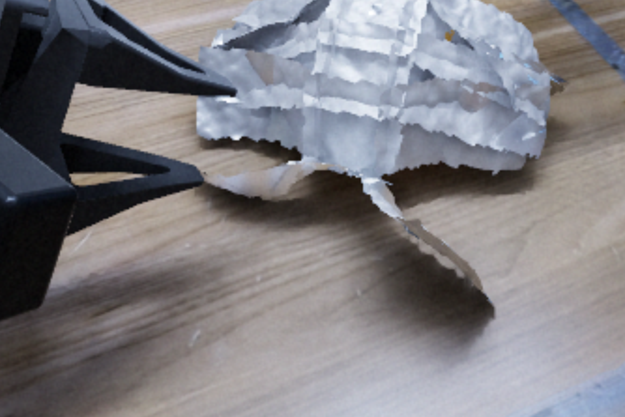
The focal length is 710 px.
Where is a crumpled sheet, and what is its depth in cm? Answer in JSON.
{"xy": [302, 83], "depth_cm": 39.3}
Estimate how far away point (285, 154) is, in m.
0.431
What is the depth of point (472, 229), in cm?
39.7
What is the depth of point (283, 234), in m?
0.390
